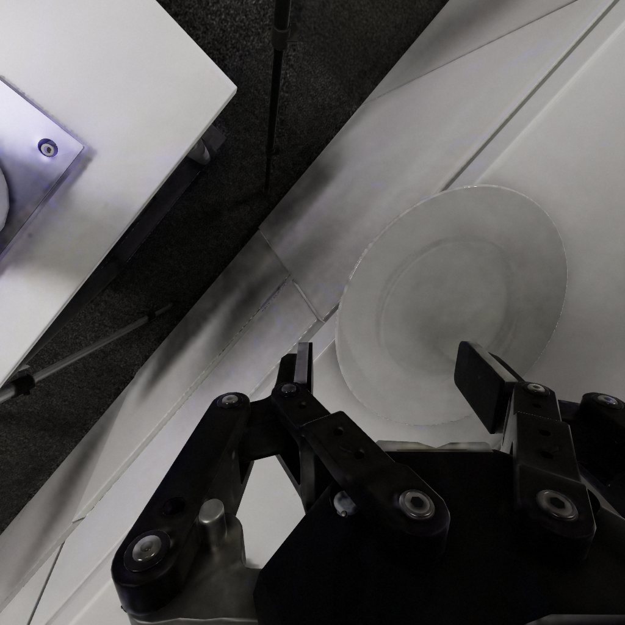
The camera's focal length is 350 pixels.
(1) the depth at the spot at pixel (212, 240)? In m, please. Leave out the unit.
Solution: 1.131
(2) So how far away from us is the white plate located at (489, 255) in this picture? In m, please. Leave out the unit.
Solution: 0.328
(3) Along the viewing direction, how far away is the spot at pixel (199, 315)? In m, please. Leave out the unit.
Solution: 0.898
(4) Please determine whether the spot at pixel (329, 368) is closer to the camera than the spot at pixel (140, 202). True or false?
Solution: true
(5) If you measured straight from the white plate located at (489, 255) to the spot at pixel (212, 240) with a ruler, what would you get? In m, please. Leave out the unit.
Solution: 0.961
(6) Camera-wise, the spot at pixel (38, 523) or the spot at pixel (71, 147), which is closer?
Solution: spot at pixel (71, 147)
